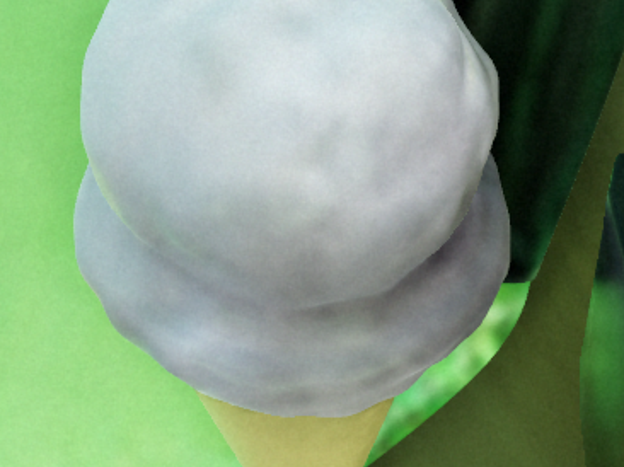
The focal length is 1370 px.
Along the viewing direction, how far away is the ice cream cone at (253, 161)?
10.0 centimetres
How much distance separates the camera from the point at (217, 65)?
10.1 centimetres
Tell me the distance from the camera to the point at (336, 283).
10.8 centimetres
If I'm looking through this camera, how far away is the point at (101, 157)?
10.9 centimetres
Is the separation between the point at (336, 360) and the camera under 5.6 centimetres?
no
